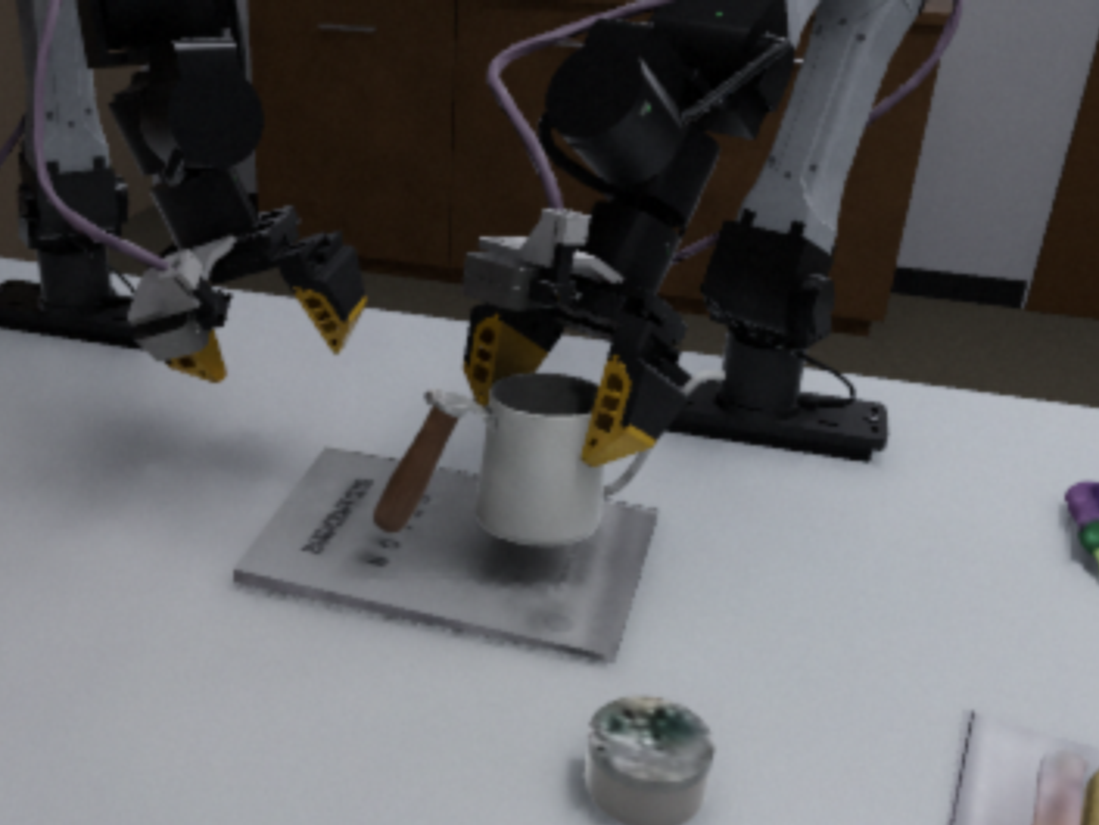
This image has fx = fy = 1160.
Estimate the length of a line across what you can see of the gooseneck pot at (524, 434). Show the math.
Actual span ≈ 10.6 cm
Edges: (507, 541), (523, 374)
Span in pixels = √((523 − 507)² + (541 − 374)²) = 168 px
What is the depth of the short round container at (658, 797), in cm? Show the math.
Actual span ≈ 5.6 cm
Edges: (585, 786), (703, 805)
Span in pixels = √((703 − 585)² + (805 − 786)²) = 120 px
Distance from the camera = focal length × actual span / span in pixels = 1160 × 5.6 / 120 = 54.1 cm
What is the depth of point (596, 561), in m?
0.741
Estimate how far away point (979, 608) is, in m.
0.719
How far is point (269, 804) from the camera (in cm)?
55.9
